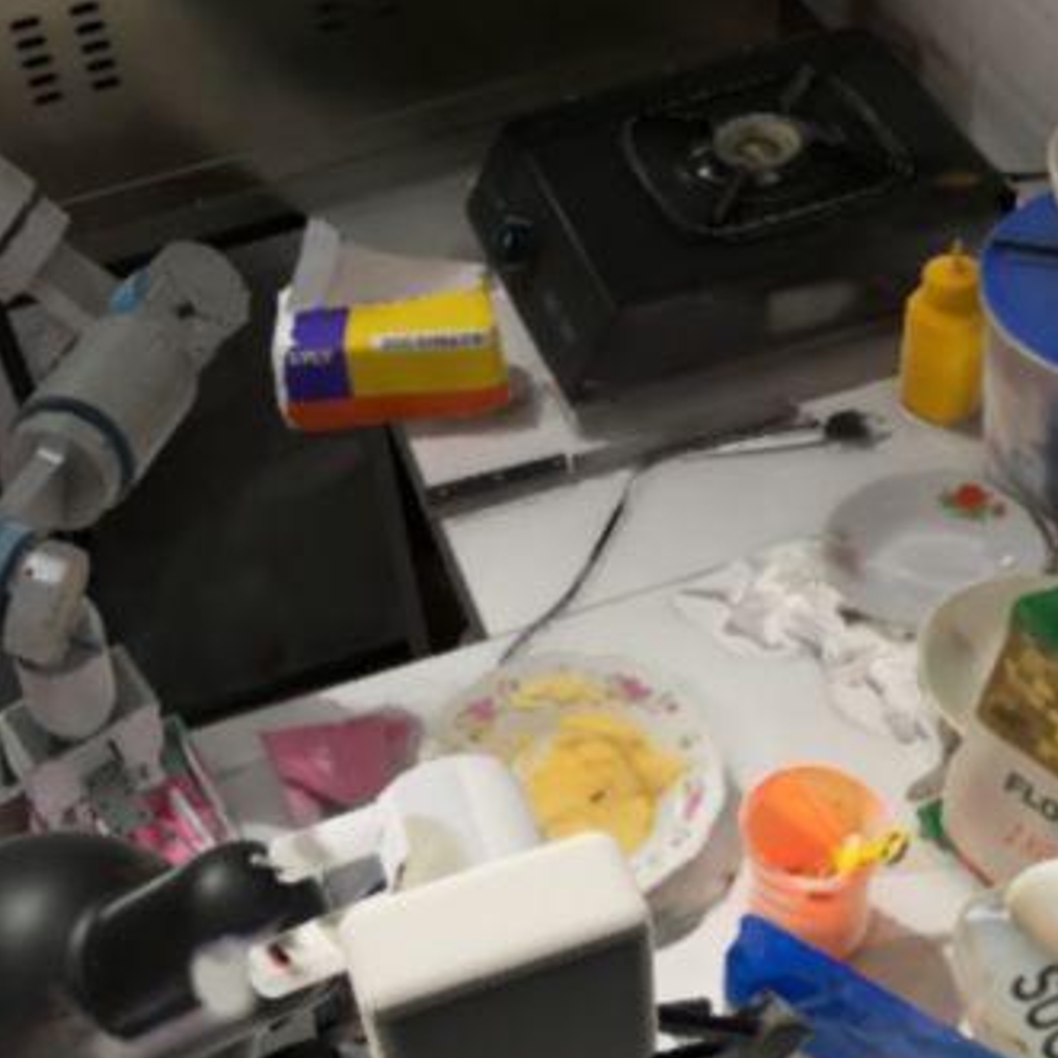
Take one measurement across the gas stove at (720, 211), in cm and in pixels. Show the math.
Real span ≈ 39.4 cm
Endpoints: (498, 280), (967, 136)
Span in the image = sqrt((967 - 498)^2 + (280 - 136)^2) = 491 px
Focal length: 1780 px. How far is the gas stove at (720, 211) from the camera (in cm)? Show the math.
Depth = focal length * real span / span in the image = 1780 * 39.4 / 491 = 142.8 cm
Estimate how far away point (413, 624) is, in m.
1.93
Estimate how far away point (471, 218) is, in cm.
156.7
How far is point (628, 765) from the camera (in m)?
1.18
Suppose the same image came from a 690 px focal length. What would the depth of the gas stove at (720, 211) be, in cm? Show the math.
Depth = focal length * real span / span in the image = 690 * 39.4 / 491 = 55.4 cm
